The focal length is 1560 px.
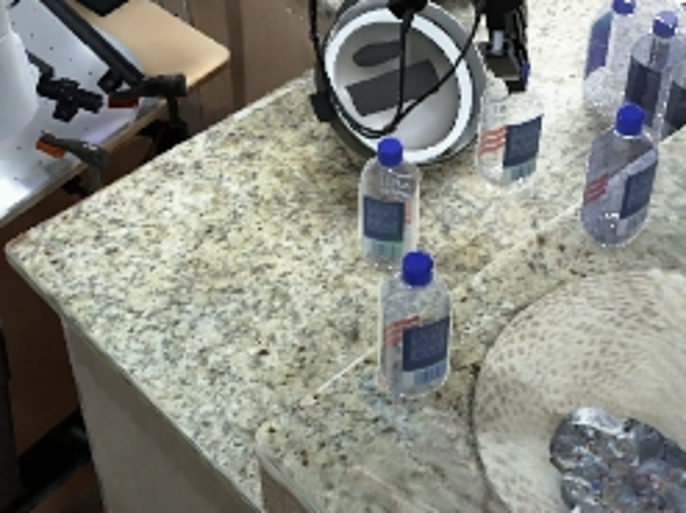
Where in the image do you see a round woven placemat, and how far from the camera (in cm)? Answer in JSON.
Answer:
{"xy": [623, 336], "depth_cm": 161.2}

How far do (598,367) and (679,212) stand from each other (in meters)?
0.246

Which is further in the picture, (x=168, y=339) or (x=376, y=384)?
(x=168, y=339)

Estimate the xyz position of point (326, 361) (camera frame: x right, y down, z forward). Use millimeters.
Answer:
(-18, 117, 1750)

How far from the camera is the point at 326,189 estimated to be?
1.919m

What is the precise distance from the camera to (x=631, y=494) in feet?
4.782

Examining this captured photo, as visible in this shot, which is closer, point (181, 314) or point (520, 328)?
point (520, 328)

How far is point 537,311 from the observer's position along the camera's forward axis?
163.5 cm

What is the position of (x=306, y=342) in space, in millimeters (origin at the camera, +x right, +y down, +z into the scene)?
(-40, 97, 1768)

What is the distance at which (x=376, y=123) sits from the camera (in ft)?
6.390

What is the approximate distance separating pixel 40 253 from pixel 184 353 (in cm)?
23.1

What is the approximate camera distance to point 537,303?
5.386ft

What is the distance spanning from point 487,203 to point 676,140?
247 millimetres

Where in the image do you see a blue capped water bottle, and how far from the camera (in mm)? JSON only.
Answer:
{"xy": [604, 206], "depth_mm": 1645}

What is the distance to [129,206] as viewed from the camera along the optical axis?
74.96 inches

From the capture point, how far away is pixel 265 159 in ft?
6.408

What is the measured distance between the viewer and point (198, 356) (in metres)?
1.757

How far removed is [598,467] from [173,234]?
2.099ft

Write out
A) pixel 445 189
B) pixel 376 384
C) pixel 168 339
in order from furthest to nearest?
pixel 445 189 → pixel 168 339 → pixel 376 384
